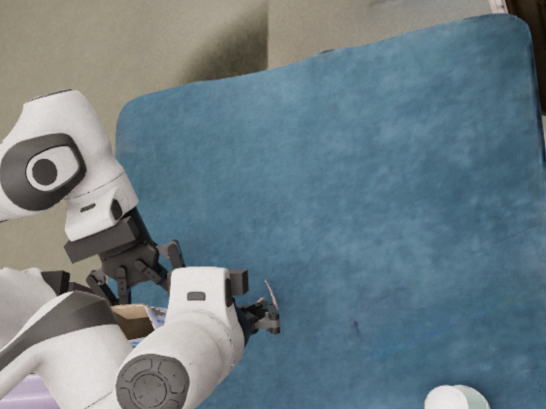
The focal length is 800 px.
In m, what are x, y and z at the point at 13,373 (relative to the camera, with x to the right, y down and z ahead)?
(-0.250, 0.163, 0.764)

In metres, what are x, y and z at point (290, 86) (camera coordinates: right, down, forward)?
(0.028, -0.189, 1.295)

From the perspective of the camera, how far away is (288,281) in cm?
118.2

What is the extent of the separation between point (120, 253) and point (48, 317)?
0.254m

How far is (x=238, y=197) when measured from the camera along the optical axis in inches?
49.87

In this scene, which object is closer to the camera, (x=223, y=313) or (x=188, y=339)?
(x=188, y=339)

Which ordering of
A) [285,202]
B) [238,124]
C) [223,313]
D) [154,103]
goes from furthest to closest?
[154,103]
[238,124]
[285,202]
[223,313]

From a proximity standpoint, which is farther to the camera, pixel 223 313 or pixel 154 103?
pixel 154 103

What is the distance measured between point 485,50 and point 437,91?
0.290 feet

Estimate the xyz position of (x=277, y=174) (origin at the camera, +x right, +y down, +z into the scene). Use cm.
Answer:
(0.8, -4.6, 125.0)

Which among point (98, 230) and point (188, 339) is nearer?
point (188, 339)

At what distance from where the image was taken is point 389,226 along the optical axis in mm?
1145

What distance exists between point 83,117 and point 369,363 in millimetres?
501

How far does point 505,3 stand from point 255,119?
1.401 feet

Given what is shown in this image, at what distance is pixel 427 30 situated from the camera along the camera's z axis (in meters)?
1.226

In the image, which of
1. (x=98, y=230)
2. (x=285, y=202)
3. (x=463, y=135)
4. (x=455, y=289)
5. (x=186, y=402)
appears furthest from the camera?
(x=285, y=202)

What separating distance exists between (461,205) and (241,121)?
1.294ft

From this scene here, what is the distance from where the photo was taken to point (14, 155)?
94.2 centimetres

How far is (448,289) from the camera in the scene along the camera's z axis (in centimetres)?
108.0

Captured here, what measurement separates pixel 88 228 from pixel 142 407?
12.14 inches

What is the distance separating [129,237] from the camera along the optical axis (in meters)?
1.002

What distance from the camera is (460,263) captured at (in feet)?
3.562

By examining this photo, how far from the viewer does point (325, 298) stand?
1.149 metres
